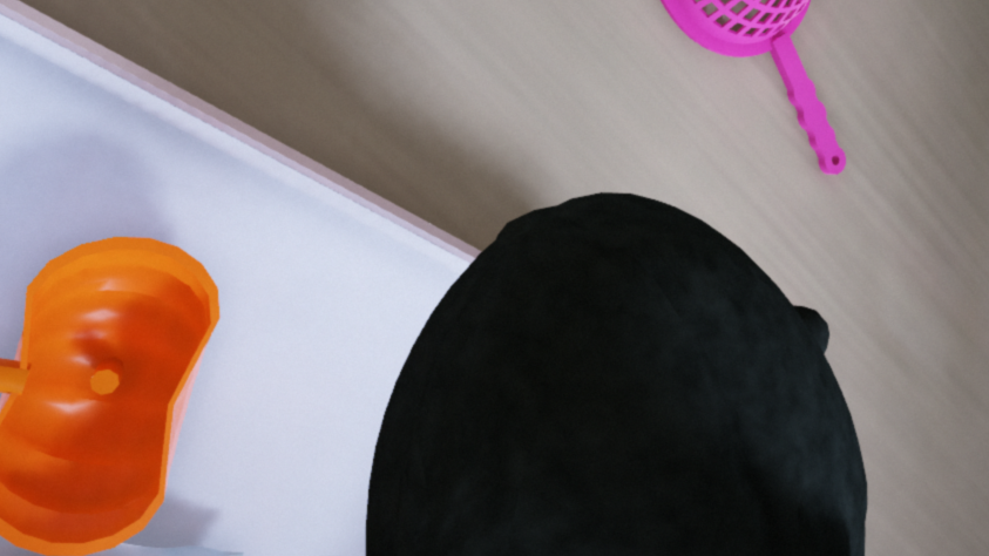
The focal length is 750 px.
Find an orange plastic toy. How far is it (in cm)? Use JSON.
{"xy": [75, 361], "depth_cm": 18.3}
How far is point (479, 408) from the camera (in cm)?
8.0
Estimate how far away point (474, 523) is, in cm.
7.8
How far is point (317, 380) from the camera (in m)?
0.211
